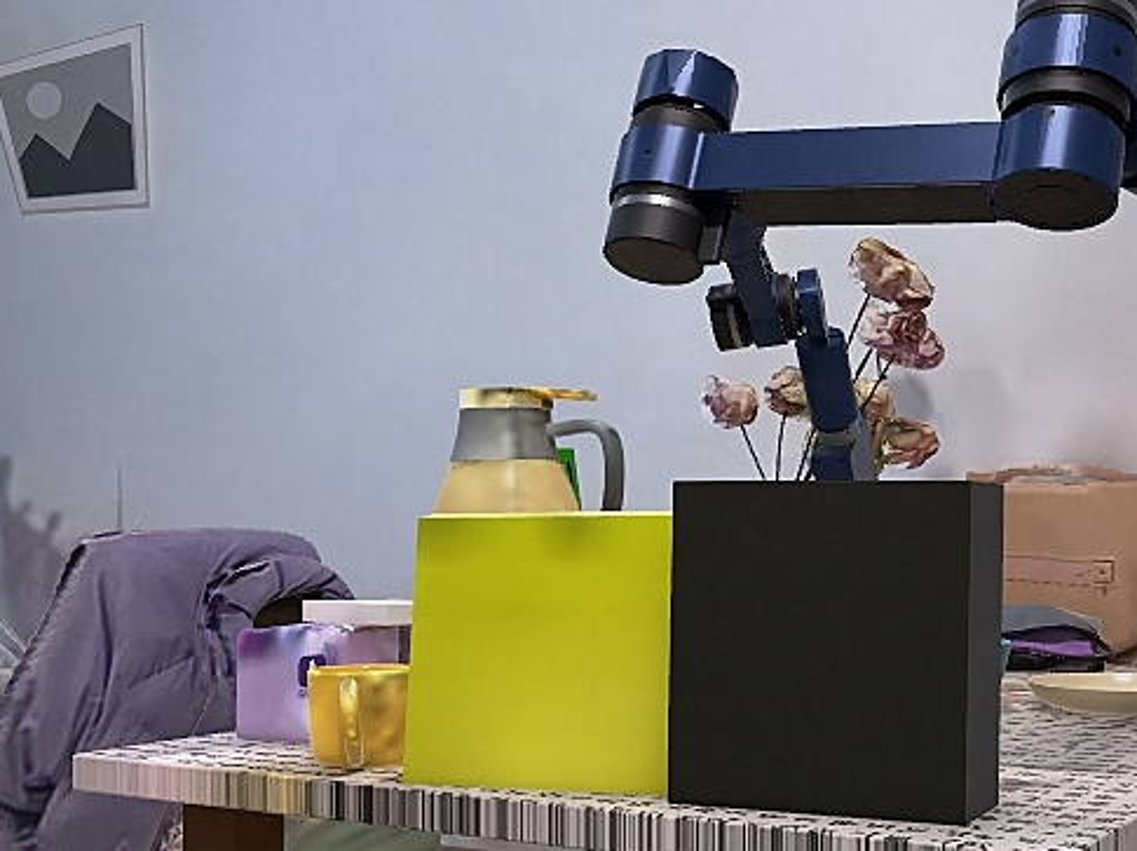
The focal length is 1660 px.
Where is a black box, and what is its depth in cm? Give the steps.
Location: (809, 709)
Edge pixels: (832, 815), (838, 481)
Size in pixels = sqrt((838 - 832)^2 + (815 - 481)^2) = 334 px
Physical size: about 21.8 cm
Depth = focal length * physical size / size in pixels = 1660 * 21.8 / 334 = 108.3 cm
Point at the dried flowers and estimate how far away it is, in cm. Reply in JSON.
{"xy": [875, 266], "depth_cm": 210.4}
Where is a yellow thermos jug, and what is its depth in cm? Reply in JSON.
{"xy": [488, 453], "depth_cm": 137.5}
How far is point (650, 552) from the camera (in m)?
1.181
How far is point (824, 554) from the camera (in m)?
1.081
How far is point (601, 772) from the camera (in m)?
1.176
